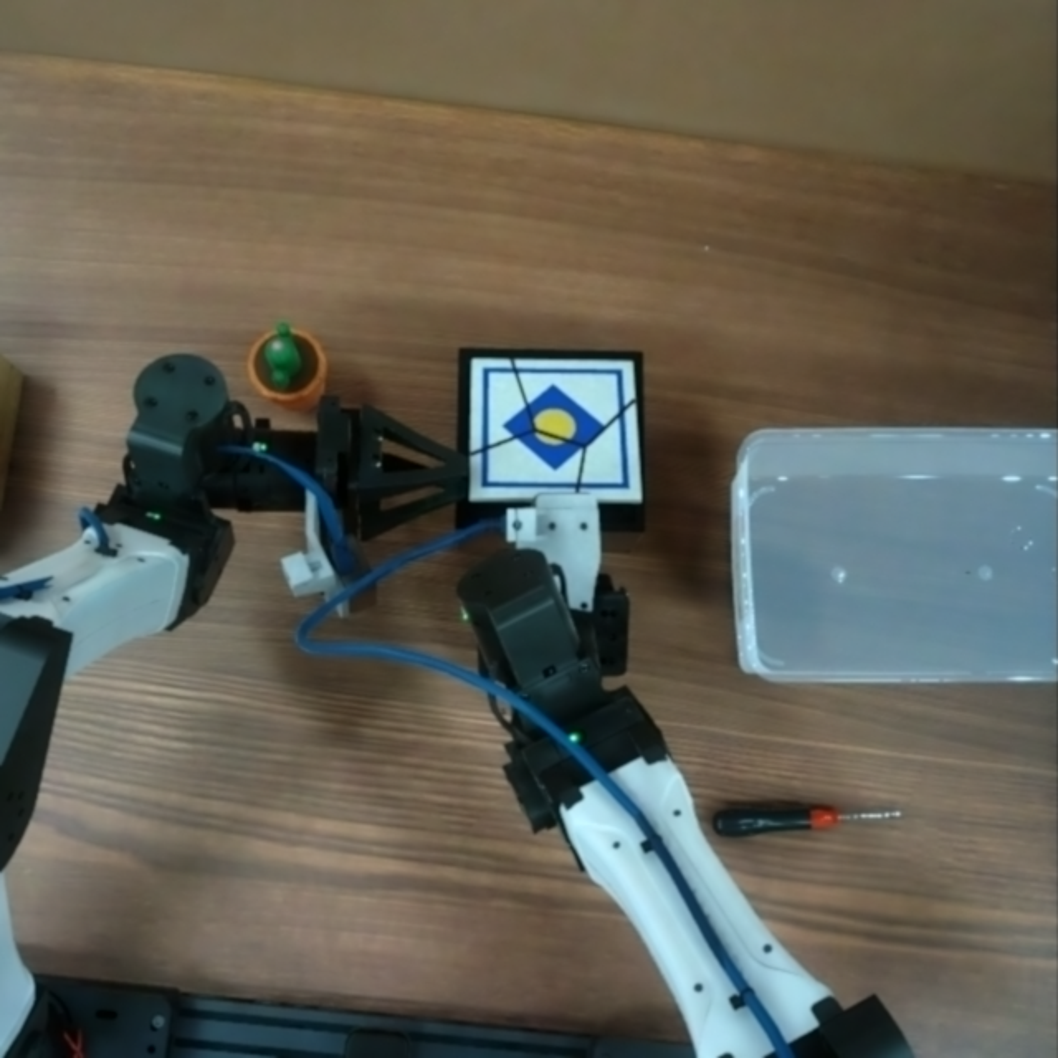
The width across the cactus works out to 63 mm.
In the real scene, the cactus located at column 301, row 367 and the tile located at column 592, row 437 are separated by 235 mm, point to point.
